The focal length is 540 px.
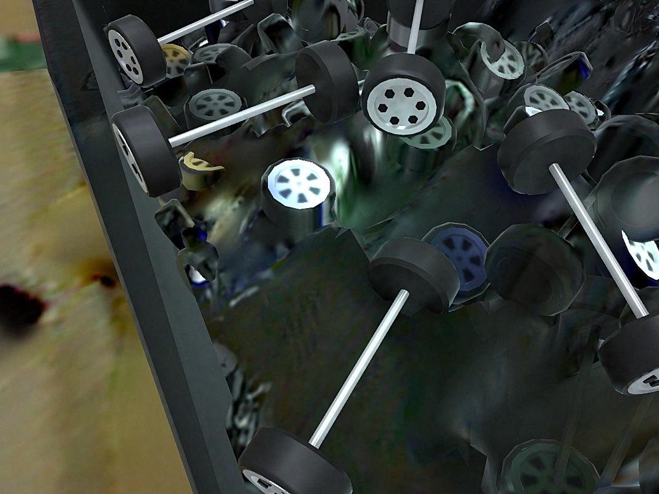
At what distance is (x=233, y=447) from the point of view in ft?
0.41

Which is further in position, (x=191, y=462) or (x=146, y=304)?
(x=146, y=304)

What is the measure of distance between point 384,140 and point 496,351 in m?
0.07

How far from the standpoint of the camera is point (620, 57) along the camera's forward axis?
0.920 feet

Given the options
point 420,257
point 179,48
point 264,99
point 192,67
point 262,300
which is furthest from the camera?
point 179,48

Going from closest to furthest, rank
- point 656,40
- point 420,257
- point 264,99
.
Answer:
point 420,257 → point 264,99 → point 656,40

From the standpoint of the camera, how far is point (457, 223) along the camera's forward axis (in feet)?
0.44

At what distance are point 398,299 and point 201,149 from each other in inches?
3.33

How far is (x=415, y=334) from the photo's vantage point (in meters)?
0.12

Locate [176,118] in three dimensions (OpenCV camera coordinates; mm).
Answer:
(-50, -42, 178)

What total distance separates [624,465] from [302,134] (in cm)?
11.2

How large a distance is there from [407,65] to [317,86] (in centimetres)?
2.6

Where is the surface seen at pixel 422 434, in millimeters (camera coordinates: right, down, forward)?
(19, 38, 108)

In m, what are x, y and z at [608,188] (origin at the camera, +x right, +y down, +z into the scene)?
(0.064, -0.013, 0.121)

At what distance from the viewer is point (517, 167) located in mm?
112

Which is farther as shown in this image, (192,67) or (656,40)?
(656,40)

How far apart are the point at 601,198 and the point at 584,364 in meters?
0.04

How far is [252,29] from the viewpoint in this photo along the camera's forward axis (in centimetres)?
19.4

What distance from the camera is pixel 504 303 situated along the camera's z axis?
0.12 meters

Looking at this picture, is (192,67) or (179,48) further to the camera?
(179,48)

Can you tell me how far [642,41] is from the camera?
27.4 cm

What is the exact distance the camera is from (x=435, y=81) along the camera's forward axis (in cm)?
12.0

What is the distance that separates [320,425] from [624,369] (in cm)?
5.3
